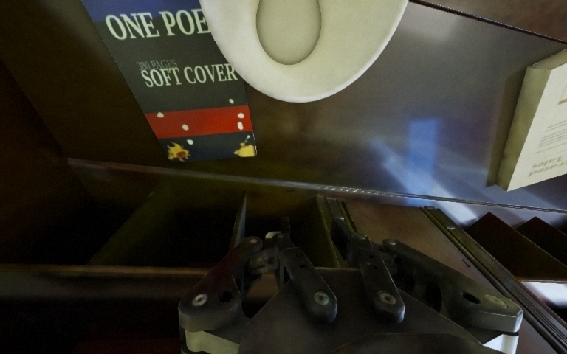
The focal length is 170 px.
Lining up the fingers on the spot at (x=40, y=351) means moving them 34.9 cm left and 18.7 cm down.
Right now, the spot at (x=394, y=94) is 18.7 cm from the gripper tips.
Seen from the wrist camera, the spot at (x=493, y=272) is offset from the fingertips by 25.1 cm right.
In my own camera frame, to point at the spot at (x=493, y=272) I have to go down.
